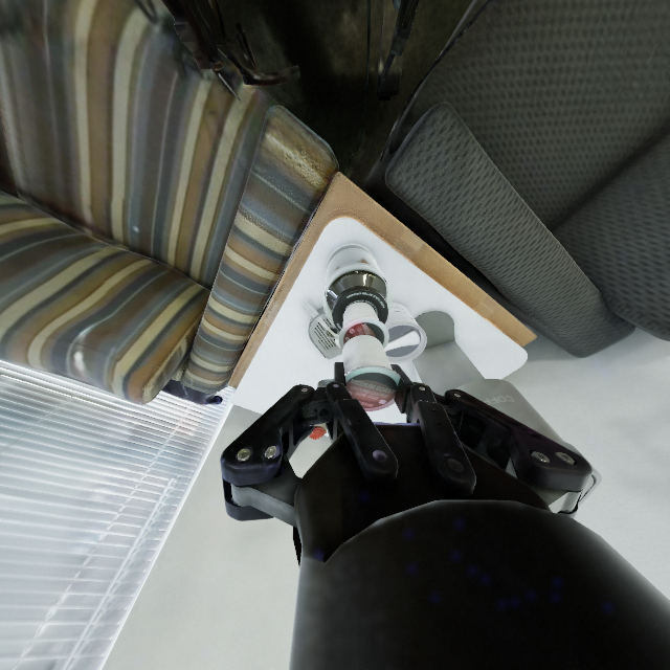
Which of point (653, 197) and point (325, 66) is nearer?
point (653, 197)

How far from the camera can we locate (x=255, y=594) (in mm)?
642

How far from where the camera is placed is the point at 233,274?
44.0cm

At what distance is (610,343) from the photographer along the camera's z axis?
54.6cm

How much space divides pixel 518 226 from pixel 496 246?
0.144 feet

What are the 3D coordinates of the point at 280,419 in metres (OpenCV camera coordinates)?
(-0.024, 0.037, 0.090)

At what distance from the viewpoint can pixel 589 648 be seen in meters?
0.022

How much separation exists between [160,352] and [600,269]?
1.060 meters

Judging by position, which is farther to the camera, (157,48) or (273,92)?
(273,92)

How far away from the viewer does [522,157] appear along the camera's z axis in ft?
1.523

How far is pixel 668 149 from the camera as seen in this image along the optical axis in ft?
1.373

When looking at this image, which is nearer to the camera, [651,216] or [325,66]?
[651,216]

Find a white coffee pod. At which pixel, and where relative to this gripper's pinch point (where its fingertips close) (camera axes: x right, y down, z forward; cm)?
(372, 356), offset (0.2, -1.6, -2.0)

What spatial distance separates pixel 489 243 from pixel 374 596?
1.742 ft

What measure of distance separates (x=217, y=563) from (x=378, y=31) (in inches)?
68.86

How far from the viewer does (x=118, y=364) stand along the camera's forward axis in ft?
1.487

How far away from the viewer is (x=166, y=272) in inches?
23.06

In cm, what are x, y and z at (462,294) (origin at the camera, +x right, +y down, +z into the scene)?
(28.8, -9.1, 45.9)
